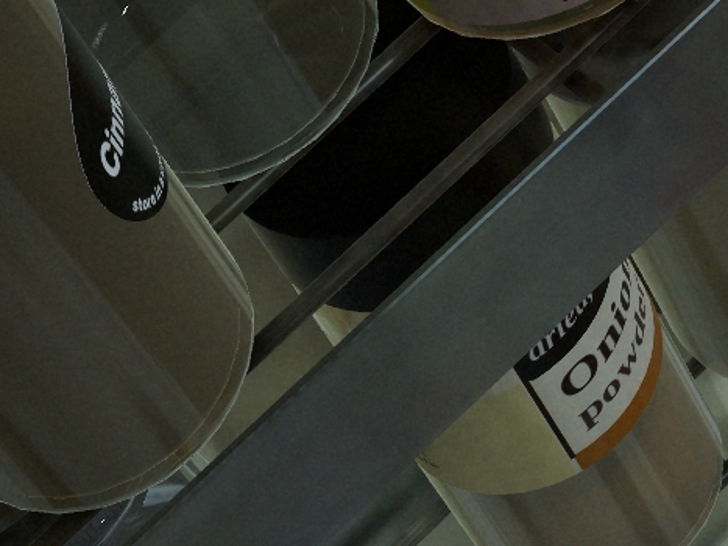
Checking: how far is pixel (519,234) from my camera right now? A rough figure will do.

0.38 meters

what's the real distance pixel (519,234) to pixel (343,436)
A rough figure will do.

0.03 meters

